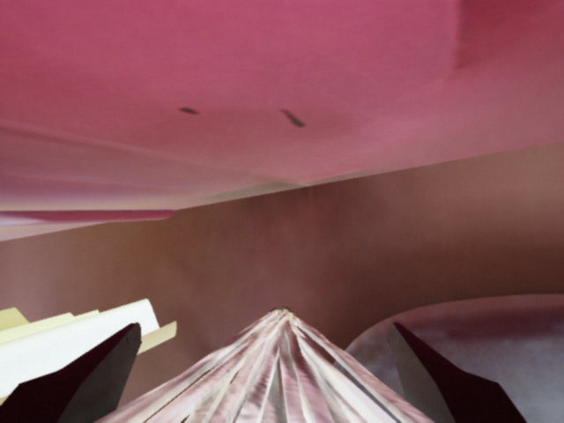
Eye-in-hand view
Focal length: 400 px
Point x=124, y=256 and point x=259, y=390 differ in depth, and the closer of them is point x=259, y=390.
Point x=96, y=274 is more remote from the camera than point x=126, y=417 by 32.0 in.
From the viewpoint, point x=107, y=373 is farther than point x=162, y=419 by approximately 1.0 in.
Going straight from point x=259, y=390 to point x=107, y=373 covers 1.5 in.
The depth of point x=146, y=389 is 32.8 in.
